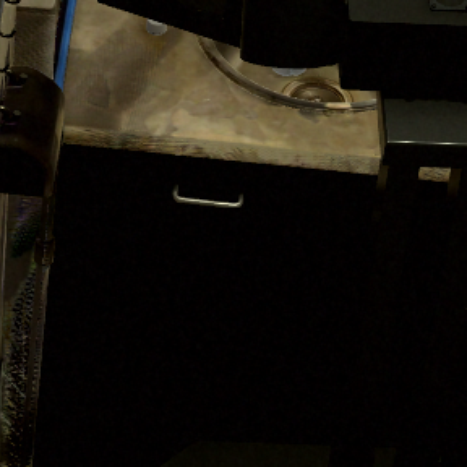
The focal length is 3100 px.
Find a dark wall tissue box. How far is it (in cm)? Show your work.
Position in the image: (25, 98)
Opposite edges: (26, 195), (33, 68)
Size in pixels = √((33 - 26)² + (195 - 68)²) = 127 px
Real size ≈ 18.5 cm
Depth = focal length × real size / size in pixels = 3100 × 18.5 / 127 = 451.6 cm
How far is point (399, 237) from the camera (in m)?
4.062
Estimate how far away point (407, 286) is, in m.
4.657
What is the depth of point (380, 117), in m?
3.992
